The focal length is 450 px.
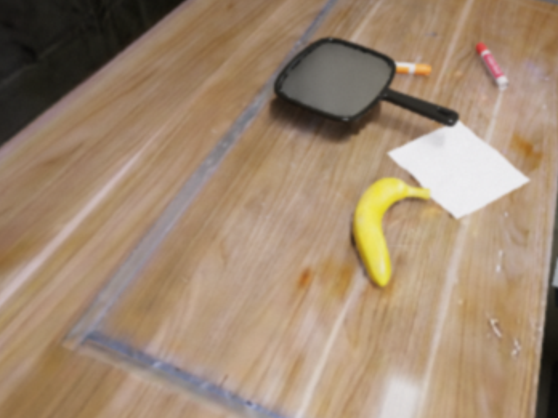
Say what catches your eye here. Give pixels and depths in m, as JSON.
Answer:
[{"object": "black hand mirror", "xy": [364, 76], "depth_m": 0.684}, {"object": "yellow banana", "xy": [374, 237], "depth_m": 0.518}, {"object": "white sheet", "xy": [481, 173], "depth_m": 0.630}]

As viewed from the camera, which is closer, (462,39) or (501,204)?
(501,204)

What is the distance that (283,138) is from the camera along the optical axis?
677mm

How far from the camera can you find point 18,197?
605 mm

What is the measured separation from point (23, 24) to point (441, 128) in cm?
59.9

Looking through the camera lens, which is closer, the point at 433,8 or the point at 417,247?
the point at 417,247

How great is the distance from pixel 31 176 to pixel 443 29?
2.507 feet

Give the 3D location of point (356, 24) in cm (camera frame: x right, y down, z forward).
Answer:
(15.6, -35.9, 88.5)

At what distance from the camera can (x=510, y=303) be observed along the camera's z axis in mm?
499

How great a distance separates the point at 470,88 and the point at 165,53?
529 mm

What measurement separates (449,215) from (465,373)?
0.216 meters

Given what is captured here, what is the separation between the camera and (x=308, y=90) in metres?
0.660

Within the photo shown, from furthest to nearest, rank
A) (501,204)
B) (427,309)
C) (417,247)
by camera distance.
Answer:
(501,204) > (417,247) > (427,309)

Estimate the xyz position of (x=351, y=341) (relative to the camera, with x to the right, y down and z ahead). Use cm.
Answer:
(8.0, 14.4, 47.3)

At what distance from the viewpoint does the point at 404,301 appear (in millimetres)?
503

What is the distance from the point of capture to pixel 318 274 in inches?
20.76

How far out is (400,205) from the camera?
594mm

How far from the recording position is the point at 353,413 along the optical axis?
1.399ft
